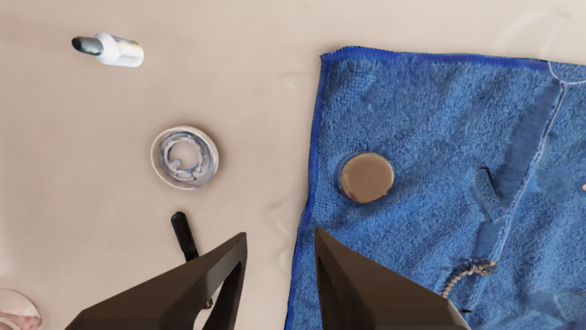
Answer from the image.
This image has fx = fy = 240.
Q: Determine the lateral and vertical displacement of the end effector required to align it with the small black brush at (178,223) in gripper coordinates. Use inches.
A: left by 3.5 / down by 1.3
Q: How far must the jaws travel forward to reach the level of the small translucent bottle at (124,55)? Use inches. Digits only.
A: 2.1
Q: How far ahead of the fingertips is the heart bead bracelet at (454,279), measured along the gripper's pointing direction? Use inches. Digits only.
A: 2.6
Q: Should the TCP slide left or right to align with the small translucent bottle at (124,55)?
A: left
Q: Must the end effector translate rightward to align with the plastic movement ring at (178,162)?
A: No
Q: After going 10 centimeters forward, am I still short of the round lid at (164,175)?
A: No
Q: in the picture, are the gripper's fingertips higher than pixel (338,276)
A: Yes
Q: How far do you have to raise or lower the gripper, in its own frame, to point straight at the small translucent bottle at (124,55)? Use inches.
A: up by 3.6
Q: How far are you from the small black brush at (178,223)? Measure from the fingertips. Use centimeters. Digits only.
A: 11.7
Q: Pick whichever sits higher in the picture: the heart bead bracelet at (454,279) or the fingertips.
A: The fingertips
